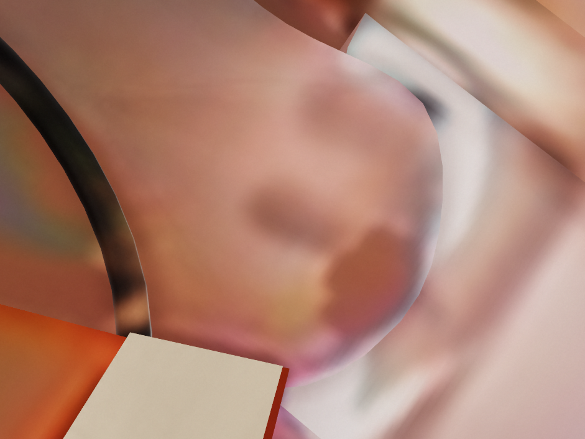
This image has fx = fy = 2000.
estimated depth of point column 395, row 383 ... 46.1 centimetres
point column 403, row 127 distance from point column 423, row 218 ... 2.3 centimetres
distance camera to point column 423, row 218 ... 46.6 centimetres
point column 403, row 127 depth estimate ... 47.1 centimetres
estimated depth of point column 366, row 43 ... 48.9 centimetres
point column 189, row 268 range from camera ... 45.2 centimetres
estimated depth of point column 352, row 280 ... 45.6 centimetres
